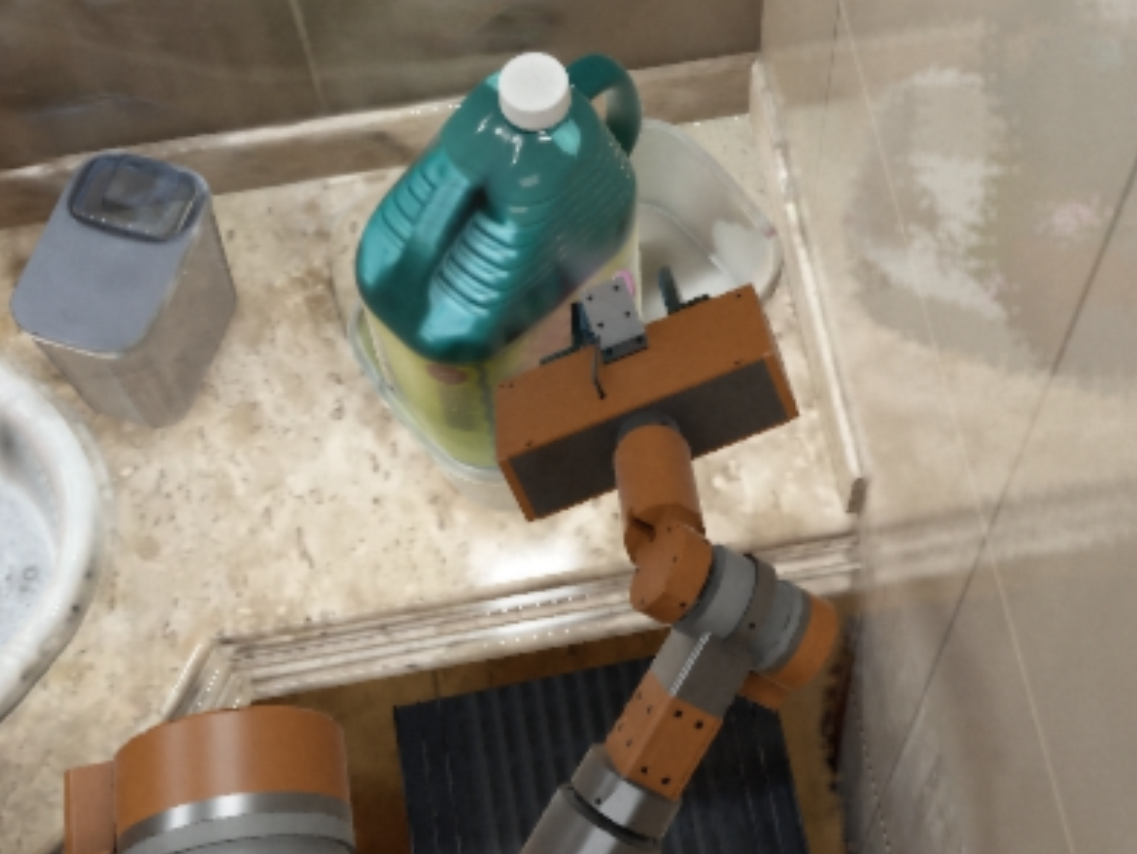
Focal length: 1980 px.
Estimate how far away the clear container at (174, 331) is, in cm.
135.9
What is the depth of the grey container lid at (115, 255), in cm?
135.2
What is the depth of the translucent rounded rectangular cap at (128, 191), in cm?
132.6
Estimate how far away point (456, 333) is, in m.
1.176
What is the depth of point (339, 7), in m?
1.320
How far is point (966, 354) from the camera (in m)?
0.958
